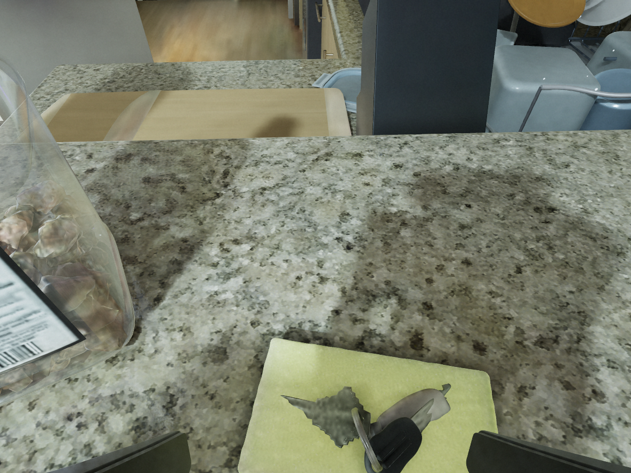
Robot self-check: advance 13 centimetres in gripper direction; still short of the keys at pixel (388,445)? No
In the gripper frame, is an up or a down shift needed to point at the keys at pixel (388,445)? down
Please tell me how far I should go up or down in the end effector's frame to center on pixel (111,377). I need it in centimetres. down 7.3
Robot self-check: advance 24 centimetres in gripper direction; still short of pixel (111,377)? No
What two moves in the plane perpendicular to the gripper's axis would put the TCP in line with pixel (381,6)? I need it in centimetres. right 7.5 and up 15.1
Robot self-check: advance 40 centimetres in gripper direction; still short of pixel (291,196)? No
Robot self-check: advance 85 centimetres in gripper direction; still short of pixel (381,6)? No
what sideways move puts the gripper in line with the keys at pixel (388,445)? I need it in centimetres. right 3.2
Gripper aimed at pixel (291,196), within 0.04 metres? Yes
